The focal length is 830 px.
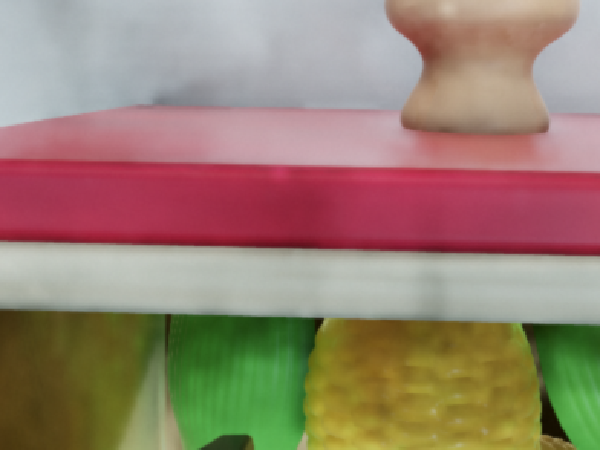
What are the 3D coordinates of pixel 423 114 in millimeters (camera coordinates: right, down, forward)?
(15, -13, 98)

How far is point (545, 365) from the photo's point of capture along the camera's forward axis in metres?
0.137

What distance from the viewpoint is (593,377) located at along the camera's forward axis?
0.135 m

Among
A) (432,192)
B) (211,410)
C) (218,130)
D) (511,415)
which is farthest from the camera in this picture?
(211,410)

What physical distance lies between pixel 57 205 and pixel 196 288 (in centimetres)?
1.2

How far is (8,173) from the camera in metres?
0.064

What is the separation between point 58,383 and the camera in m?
0.102

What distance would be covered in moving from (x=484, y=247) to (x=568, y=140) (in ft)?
0.108

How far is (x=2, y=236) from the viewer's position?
65 mm

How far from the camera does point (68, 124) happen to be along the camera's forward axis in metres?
0.099

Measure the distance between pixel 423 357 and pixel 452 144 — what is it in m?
0.045

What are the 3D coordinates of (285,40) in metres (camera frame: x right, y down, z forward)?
(-0.003, -0.032, 0.146)

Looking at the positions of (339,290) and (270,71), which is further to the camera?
(270,71)

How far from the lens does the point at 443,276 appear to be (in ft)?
0.205

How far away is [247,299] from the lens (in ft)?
0.210

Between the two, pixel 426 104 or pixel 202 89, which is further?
pixel 202 89

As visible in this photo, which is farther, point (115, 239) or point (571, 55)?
point (571, 55)

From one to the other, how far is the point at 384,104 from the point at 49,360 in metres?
0.075

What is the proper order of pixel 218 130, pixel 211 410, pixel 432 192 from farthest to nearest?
1. pixel 211 410
2. pixel 218 130
3. pixel 432 192

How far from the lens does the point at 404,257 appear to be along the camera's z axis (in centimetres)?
6.3

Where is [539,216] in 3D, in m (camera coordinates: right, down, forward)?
(0.018, -0.001, 0.061)
